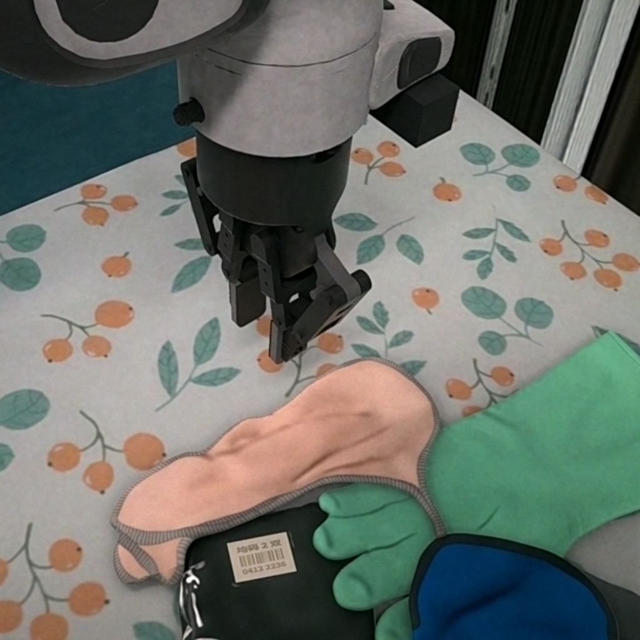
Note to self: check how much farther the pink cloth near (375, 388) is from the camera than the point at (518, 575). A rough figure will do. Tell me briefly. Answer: 4 inches more distance.
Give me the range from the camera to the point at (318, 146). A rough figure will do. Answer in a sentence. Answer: That's 15 inches.
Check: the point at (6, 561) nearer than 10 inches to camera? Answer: no
